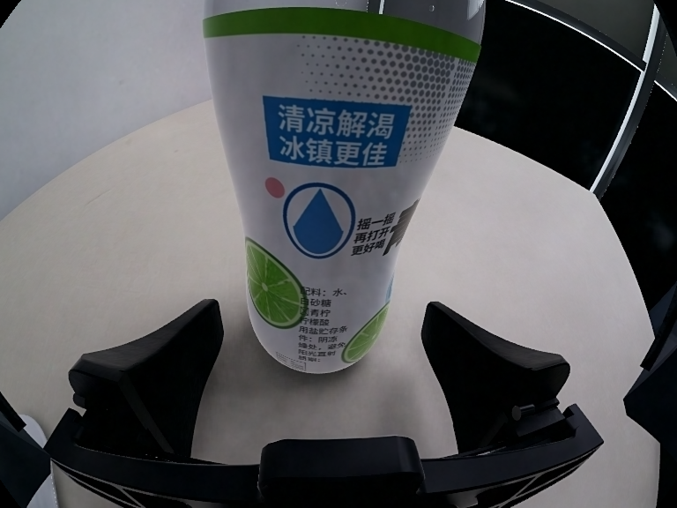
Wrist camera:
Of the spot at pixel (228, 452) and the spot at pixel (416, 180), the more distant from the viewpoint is the spot at pixel (228, 452).
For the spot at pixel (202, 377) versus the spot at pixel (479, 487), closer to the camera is the spot at pixel (479, 487).
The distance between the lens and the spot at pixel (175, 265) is 16.6 cm.
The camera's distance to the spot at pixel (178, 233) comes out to 18.7 cm.
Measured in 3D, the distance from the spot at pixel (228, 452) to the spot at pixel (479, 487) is 10.7 cm.
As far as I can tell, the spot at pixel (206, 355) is 10.2 cm from the camera.
